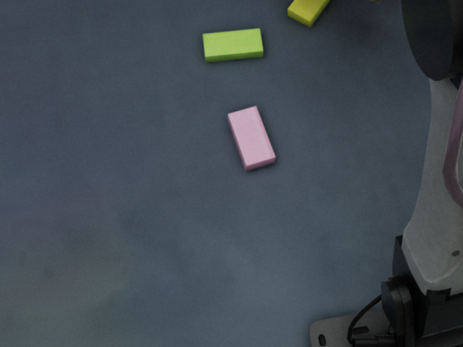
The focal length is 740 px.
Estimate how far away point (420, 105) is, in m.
0.776
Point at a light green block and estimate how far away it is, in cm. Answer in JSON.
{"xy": [237, 48], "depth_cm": 78.6}
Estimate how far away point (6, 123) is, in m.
0.744
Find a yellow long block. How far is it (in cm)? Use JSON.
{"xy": [317, 0], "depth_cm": 82.3}
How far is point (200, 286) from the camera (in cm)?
67.2
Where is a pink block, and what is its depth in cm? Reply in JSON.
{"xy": [250, 128], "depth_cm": 74.0}
